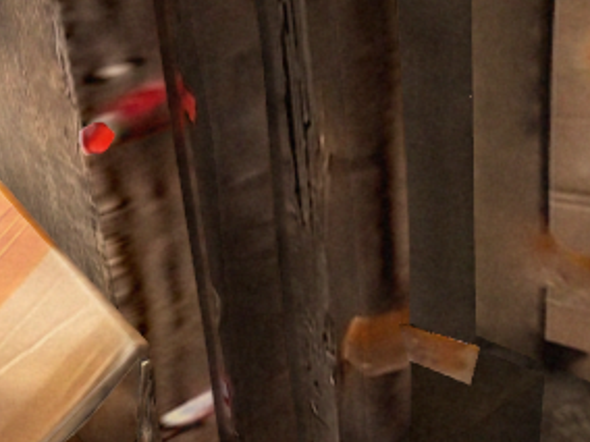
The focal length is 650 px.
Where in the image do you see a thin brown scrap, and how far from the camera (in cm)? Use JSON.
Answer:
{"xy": [150, 418], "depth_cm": 21.5}

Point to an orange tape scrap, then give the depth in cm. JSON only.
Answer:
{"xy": [464, 357], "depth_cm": 31.5}

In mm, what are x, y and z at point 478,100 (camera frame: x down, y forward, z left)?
(-73, 429, -106)

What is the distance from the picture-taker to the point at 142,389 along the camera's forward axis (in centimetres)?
20.5

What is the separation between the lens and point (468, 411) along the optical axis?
430 millimetres

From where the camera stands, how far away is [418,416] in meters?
0.43

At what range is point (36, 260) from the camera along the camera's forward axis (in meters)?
0.24

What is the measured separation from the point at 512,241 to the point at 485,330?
7.2 cm

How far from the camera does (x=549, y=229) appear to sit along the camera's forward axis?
42.2 cm

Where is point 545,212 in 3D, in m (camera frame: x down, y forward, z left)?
(-0.004, 0.420, -0.141)

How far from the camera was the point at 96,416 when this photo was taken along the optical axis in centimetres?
28.9

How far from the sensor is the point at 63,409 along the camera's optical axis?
0.20 meters

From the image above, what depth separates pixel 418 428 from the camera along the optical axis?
16.36 inches
